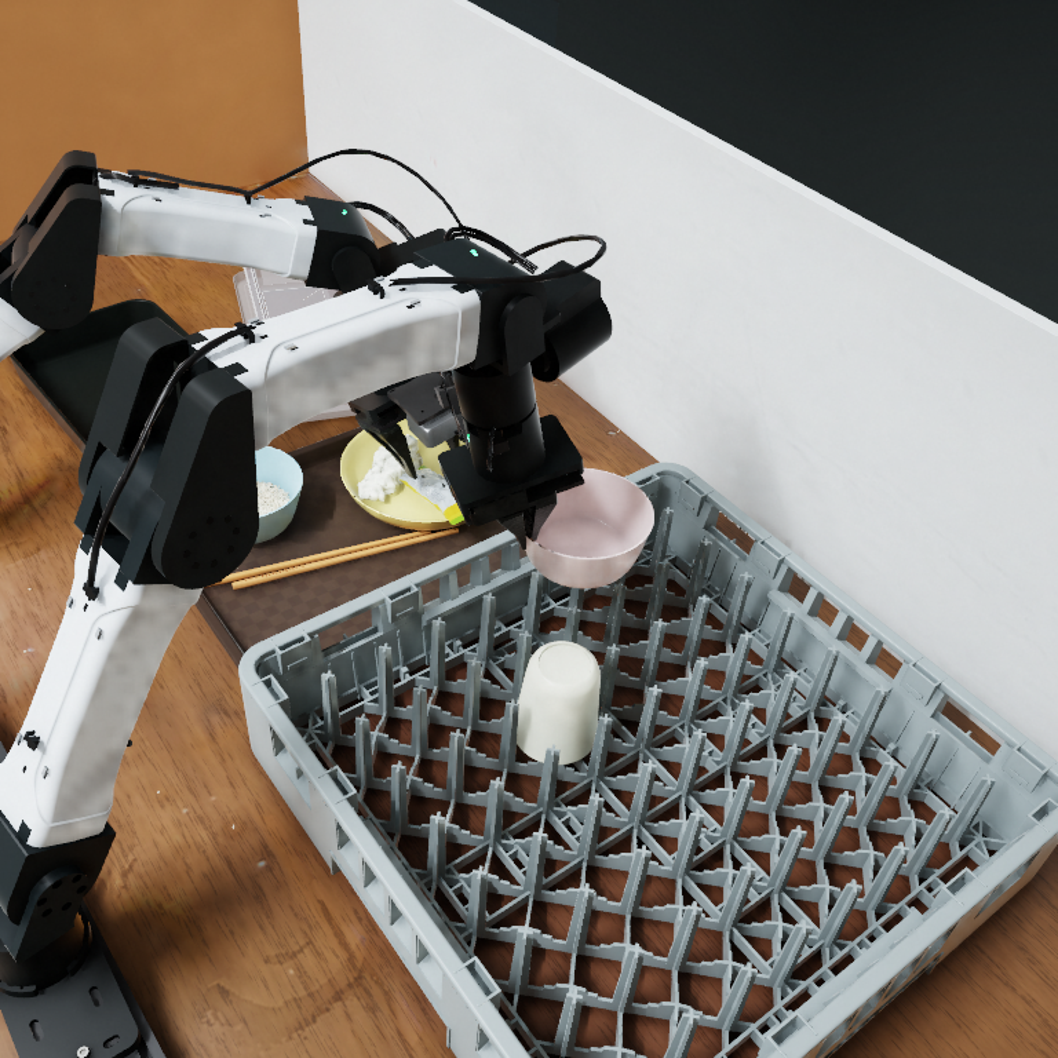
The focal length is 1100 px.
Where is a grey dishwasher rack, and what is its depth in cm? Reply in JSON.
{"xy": [398, 904], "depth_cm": 75.0}
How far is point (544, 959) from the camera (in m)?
0.832
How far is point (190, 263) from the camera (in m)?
1.540
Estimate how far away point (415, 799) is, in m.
0.926
